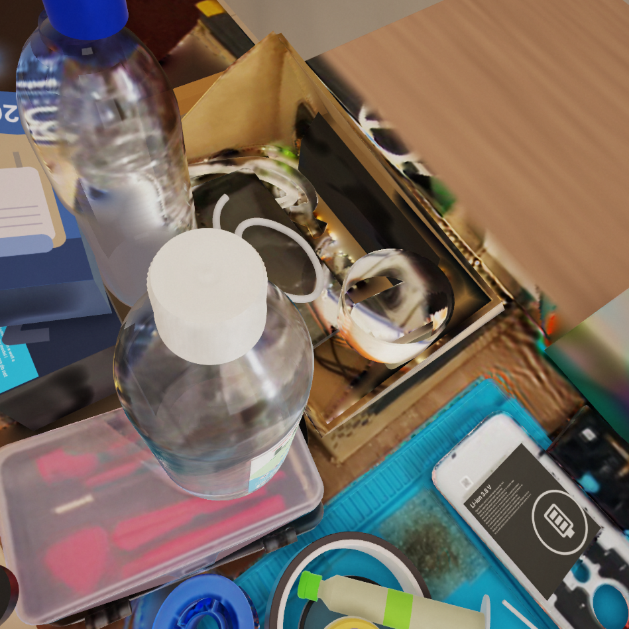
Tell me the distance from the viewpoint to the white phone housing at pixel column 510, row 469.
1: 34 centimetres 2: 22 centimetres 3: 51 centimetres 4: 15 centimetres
1: 34 centimetres
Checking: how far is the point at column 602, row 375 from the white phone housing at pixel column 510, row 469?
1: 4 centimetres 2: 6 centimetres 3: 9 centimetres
3: 9 centimetres
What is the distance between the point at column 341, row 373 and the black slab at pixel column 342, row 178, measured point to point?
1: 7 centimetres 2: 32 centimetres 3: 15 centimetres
3: 15 centimetres
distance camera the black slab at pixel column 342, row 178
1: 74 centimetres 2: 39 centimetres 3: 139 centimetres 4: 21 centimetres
2: 39 centimetres
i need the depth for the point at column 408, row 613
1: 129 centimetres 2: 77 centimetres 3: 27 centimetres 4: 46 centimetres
3: 27 centimetres
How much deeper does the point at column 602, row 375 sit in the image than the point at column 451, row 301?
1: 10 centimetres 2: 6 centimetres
2: 6 centimetres
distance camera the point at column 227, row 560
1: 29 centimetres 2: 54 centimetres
1: 29 centimetres
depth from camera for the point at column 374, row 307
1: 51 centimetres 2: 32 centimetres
2: 32 centimetres
